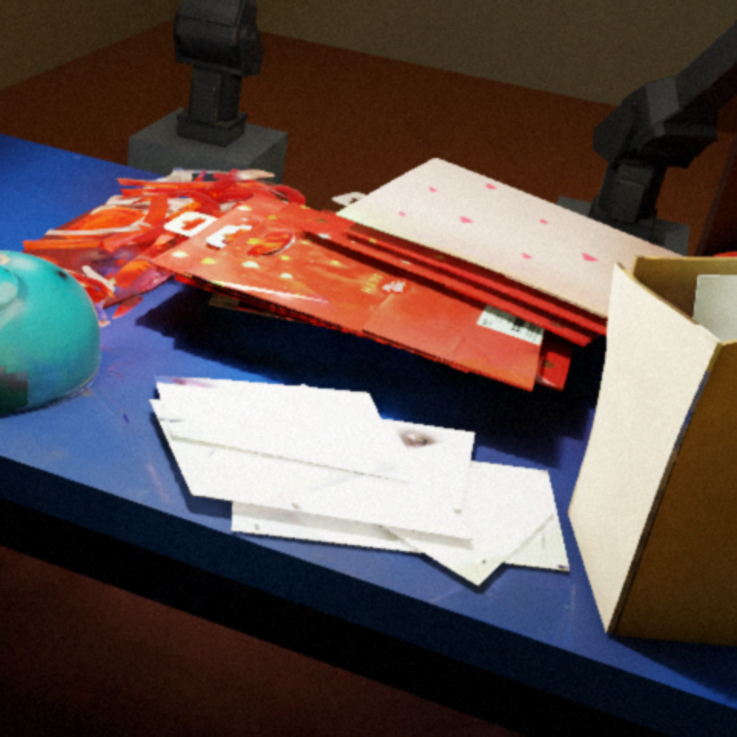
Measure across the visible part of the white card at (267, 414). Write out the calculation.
Actual span ≈ 15.8 cm
Endpoints: (158, 393), (389, 438)
Span in the image = sqrt((389 - 158)^2 + (438 - 393)^2) = 235 px
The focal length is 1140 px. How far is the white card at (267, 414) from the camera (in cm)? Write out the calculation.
Depth = focal length * actual span / span in the image = 1140 * 15.8 / 235 = 76.6 cm
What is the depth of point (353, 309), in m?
0.809
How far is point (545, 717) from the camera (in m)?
0.665
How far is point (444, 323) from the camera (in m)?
0.814
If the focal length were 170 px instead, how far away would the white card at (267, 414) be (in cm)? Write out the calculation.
Depth = focal length * actual span / span in the image = 170 * 15.8 / 235 = 11.4 cm
